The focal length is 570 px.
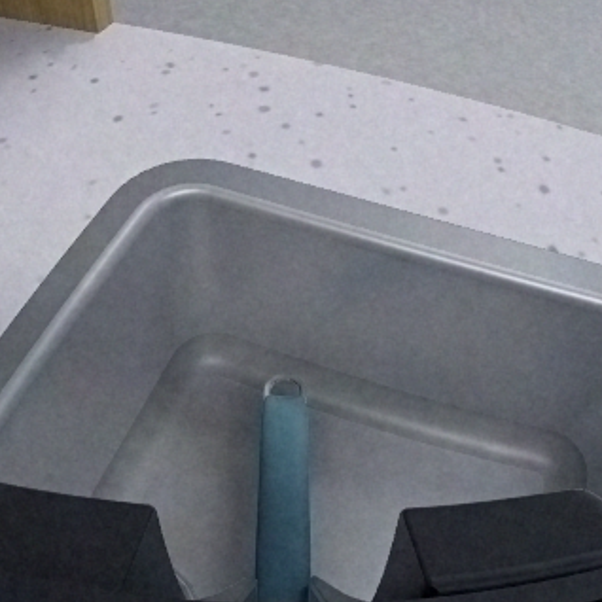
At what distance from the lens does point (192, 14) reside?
1.404 m

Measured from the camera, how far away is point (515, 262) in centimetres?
14.8

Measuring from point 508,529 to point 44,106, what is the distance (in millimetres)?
202

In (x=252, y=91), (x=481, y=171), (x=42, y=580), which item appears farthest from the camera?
(x=252, y=91)

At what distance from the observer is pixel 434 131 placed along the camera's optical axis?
0.602 feet

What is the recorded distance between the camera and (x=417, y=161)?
0.572 feet

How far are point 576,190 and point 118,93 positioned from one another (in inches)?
6.45

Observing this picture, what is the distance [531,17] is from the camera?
57.64 inches

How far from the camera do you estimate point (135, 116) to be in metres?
0.184

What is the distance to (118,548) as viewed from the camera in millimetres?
42

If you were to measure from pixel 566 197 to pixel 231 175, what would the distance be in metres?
0.105

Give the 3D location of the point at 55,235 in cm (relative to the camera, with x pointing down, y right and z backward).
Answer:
(-1.6, -7.0, -15.3)

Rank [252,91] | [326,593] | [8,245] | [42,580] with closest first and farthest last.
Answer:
[42,580] < [326,593] < [8,245] < [252,91]

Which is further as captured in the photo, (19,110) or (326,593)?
(19,110)

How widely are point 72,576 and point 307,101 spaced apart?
0.587ft

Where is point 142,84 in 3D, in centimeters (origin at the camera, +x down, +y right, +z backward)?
(-7.9, -5.9, -19.6)

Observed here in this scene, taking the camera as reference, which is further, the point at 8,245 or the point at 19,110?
the point at 19,110

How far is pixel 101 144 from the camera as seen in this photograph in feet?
0.576

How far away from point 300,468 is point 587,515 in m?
0.116

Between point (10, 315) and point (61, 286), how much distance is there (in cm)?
1.6

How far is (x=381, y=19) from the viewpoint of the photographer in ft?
4.612

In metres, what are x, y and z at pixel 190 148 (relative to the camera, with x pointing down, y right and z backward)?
(-0.048, -0.035, -0.175)
